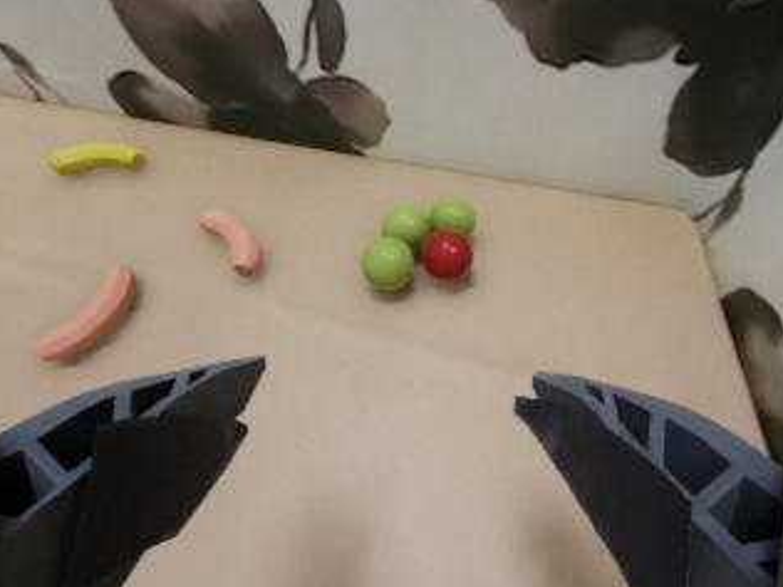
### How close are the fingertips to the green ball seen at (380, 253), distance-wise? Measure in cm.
13.9 cm

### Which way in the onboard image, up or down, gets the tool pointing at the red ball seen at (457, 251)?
up

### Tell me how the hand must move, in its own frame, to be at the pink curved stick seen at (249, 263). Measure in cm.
10.0 cm to the left, 0.4 cm up, 15.2 cm forward

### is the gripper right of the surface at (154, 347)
yes

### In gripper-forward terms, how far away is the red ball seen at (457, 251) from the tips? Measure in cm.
14.4 cm

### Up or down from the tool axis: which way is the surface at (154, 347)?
down

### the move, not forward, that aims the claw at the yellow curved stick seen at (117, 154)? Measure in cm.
22.6 cm to the left, 7.4 cm up

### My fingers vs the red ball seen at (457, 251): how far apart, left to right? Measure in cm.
3.3 cm to the right

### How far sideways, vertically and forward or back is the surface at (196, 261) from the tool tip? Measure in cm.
14.2 cm to the left, 0.2 cm up, 16.9 cm forward

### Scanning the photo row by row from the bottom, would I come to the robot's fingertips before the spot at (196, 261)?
yes

